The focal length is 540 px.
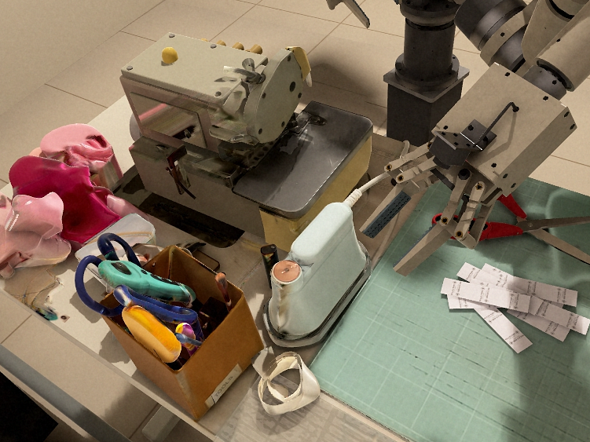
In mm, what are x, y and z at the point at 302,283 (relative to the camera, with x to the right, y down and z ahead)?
(8, 71, 616)

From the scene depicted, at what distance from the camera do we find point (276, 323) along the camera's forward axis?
657 mm

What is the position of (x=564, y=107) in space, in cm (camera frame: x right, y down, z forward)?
(21.3, -8.9, 42.9)

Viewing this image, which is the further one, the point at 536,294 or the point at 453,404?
the point at 536,294

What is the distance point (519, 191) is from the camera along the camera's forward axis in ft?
2.65

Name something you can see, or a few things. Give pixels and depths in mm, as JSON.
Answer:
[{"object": "red handled scissors", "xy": [531, 225], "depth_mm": 749}, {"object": "cream ribbon coil", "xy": [306, 390], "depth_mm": 616}, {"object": "pale pink fabric", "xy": [31, 246], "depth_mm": 777}, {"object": "overlock sewing machine", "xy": [196, 131], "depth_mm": 748}, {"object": "mint pressing iron", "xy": [319, 248], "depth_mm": 632}, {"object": "sewing machine cloth plate", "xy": [328, 144], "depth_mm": 779}]

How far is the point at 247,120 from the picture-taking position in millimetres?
676

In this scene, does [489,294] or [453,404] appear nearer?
[453,404]

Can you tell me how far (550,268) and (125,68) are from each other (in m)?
0.64

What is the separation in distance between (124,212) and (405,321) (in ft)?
1.49

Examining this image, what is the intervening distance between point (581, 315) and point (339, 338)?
29.6cm

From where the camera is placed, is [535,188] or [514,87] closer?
[514,87]

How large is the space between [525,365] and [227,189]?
1.437ft

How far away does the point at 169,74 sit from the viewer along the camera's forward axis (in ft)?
2.43

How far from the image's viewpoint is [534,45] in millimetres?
593

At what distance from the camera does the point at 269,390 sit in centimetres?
61.8

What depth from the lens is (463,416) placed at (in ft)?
1.96

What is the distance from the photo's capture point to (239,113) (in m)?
0.68
